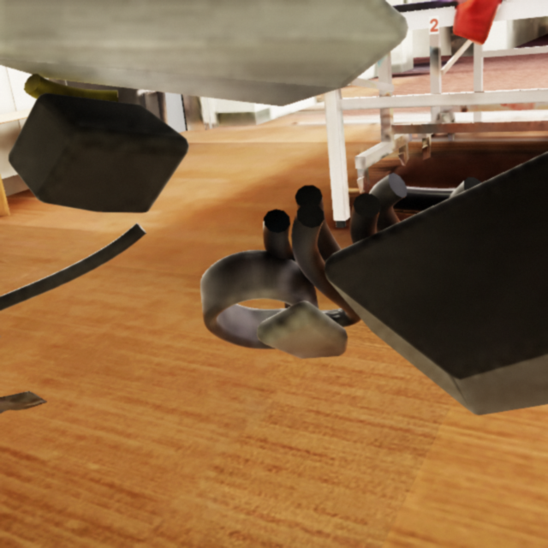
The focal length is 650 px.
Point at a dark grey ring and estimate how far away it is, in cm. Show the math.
Location: (285, 285)
Edge pixels: (200, 287), (323, 312)
Size in pixels = sqrt((323 - 200)^2 + (312 - 287)^2) = 126 px
Physical size: about 4.1 cm
Distance = focal length * physical size / size in pixels = 650 * 4.1 / 126 = 21.2 cm
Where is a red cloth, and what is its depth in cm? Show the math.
Location: (475, 16)
Edge pixels: (454, 8), (492, 23)
Size in pixels = sqrt((492 - 454)^2 + (23 - 8)^2) = 41 px
Physical size: about 11.5 cm
Distance = focal length * physical size / size in pixels = 650 * 11.5 / 41 = 182.3 cm
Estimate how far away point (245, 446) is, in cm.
123.3
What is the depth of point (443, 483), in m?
1.085
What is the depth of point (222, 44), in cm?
19.0
